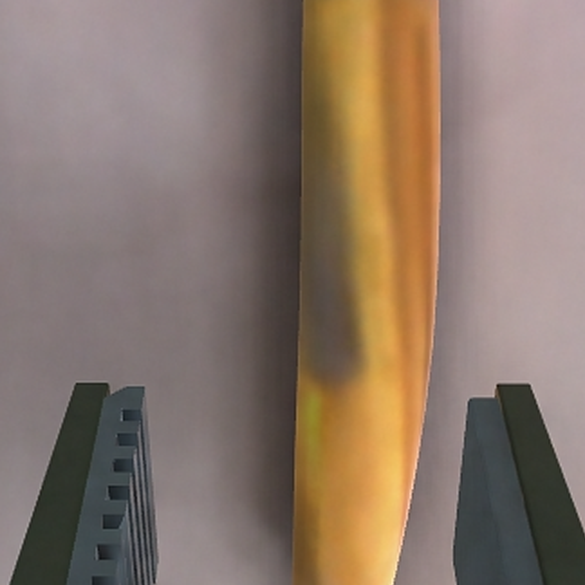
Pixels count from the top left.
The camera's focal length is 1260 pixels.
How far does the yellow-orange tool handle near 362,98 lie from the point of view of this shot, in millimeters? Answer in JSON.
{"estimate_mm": 151}
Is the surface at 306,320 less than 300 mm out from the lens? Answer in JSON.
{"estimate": true}
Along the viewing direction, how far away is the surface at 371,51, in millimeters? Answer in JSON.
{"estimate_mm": 149}
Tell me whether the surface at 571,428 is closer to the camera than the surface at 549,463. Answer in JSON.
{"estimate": false}
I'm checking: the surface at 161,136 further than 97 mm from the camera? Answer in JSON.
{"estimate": true}
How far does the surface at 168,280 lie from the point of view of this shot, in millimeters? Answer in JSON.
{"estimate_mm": 183}
